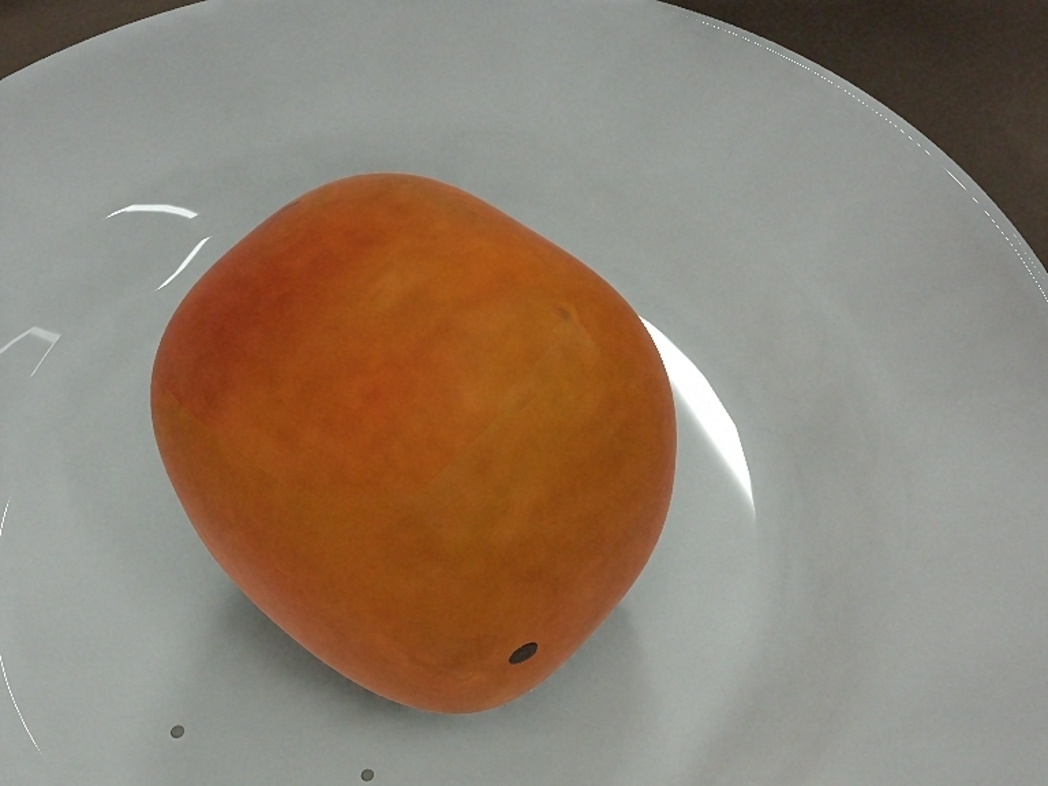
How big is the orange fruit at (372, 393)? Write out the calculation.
Real size ≈ 7.0 cm
Opposite edges: (217, 260), (618, 604)
Size in pixels = √((618 - 217)² + (604 - 260)²) = 528 px
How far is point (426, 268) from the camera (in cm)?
17.2
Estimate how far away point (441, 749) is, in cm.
20.9
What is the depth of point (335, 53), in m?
0.276
